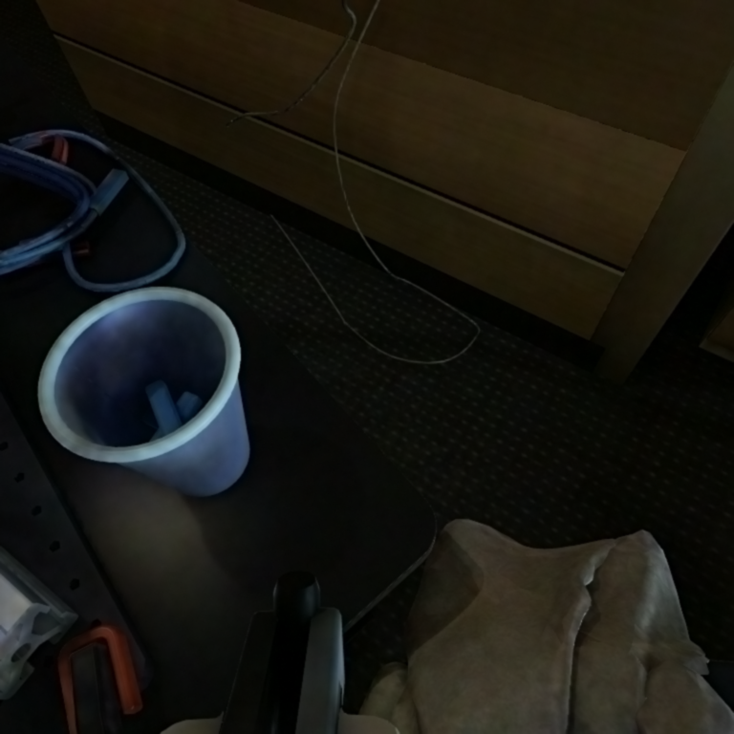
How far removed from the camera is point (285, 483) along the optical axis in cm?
33.3

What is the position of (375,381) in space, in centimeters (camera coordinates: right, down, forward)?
(1.7, 3.0, 117.5)

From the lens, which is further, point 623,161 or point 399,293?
point 399,293

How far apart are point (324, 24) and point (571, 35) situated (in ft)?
1.291

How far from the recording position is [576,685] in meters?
0.278

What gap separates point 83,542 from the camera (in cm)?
31.1

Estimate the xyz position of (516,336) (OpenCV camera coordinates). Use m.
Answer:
(0.318, -0.064, 1.214)

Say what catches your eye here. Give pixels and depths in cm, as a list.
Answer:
- cup [102,359]: 28.2 cm
- cable hank [14,155]: 41.8 cm

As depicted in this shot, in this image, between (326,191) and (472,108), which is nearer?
(472,108)

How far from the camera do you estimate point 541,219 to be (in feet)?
3.056

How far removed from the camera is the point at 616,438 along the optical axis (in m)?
1.086

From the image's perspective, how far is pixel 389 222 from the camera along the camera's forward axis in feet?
3.834

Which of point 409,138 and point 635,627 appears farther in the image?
point 409,138

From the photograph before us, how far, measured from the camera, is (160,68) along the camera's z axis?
1.226 m

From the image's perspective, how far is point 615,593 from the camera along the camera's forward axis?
1.132 feet

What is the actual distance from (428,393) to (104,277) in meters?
0.809

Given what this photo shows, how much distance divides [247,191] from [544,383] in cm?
84.1

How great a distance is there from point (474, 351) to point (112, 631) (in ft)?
3.287
